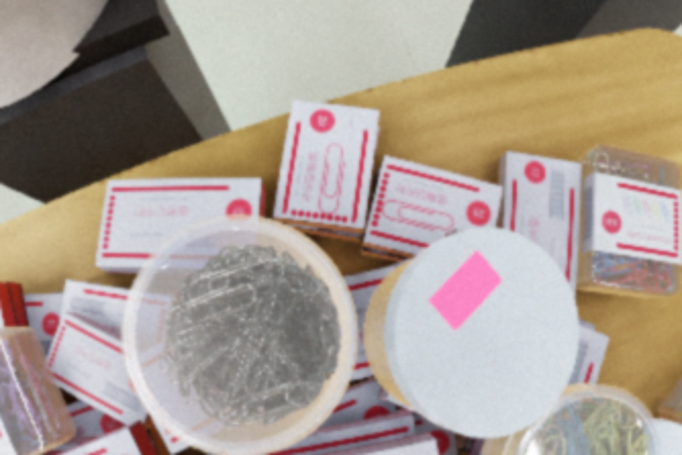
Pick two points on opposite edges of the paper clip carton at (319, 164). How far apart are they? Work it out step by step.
True size ~ 3.7 cm
Edges: (282, 160), (371, 171)
Apparent size = sqrt((371 - 282)**2 + (171 - 160)**2) = 90 px
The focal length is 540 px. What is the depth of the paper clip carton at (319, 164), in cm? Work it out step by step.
Depth = focal length * true size / apparent size = 540 * 3.7 / 90 = 22.2 cm
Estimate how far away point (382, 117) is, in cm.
25.1
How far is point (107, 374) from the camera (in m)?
0.201
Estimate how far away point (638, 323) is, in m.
0.242
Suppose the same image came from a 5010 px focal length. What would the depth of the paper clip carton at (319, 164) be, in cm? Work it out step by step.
Depth = focal length * true size / apparent size = 5010 * 3.7 / 90 = 206.0 cm
